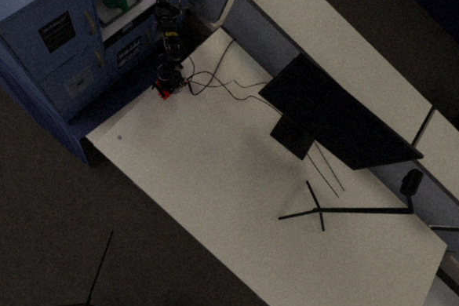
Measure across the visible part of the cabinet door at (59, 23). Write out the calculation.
Actual size ≈ 25.9 cm
Edges: (15, 55), (91, 1)
Size in pixels = √((91 − 15)² + (55 − 1)²) = 93 px
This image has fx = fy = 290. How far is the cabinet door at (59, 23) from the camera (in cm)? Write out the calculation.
Depth = focal length × actual size ÷ size in pixels = 290 × 25.9 ÷ 93 = 80.8 cm
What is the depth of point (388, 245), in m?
1.375
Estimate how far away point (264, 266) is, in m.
1.187
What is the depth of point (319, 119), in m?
1.112
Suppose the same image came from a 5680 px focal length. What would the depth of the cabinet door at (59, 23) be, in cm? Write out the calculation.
Depth = focal length × actual size ÷ size in pixels = 5680 × 25.9 ÷ 93 = 1581.8 cm
